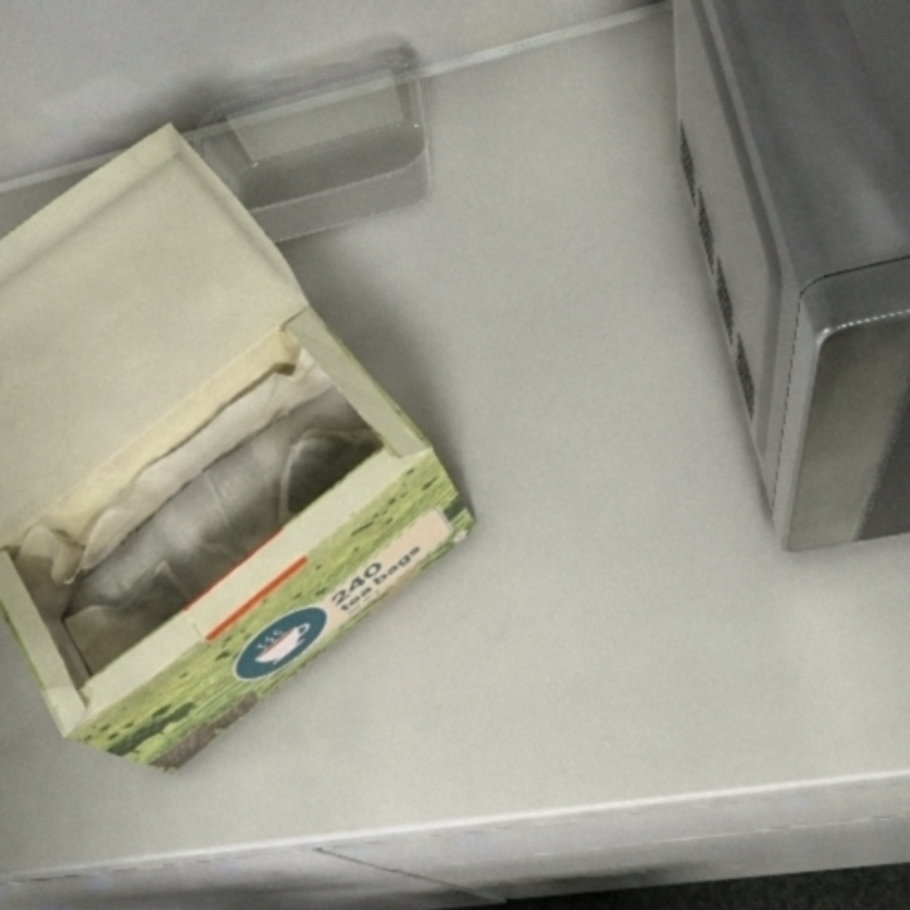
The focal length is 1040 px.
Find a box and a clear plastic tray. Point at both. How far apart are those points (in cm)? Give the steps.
Box: pixel (134, 410), depth ≈ 61.7 cm
Clear plastic tray: pixel (272, 155), depth ≈ 82.8 cm
Gap across the image ≈ 23.2 cm
Depth gap = 82.8 - 61.7 = 21.1 cm
Distance = √(gap across the image² + depth gap²) = √(23.2² + 21.1²) = 31.4 cm
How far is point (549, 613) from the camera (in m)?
0.64
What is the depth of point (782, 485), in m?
0.54
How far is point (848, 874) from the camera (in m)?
1.34
